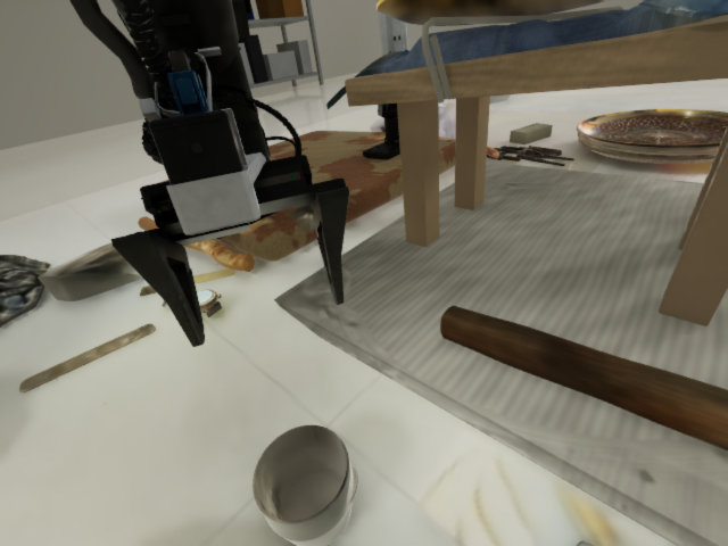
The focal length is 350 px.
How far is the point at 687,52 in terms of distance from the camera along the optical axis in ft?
0.775

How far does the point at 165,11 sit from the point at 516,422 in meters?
0.352

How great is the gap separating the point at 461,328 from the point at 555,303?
0.138 metres

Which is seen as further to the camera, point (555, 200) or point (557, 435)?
point (555, 200)

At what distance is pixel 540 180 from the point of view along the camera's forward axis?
0.727 metres

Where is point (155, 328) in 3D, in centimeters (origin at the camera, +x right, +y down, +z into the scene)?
(-27.7, 7.3, 47.1)

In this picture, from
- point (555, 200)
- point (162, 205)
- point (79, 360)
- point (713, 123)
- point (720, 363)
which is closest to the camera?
point (162, 205)

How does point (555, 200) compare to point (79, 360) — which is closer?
point (79, 360)

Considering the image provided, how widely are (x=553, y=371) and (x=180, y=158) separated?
0.322 meters

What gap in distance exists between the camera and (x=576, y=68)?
0.283 metres

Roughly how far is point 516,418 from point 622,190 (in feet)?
1.807

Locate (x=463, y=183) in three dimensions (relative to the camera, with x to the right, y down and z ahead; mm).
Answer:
(177, -159, 632)

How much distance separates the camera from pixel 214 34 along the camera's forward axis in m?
0.185

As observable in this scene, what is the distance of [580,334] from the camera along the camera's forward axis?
367mm

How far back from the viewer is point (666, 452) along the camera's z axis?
26.2 cm

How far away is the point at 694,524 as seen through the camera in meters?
0.224

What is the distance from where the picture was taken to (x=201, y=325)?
245 millimetres
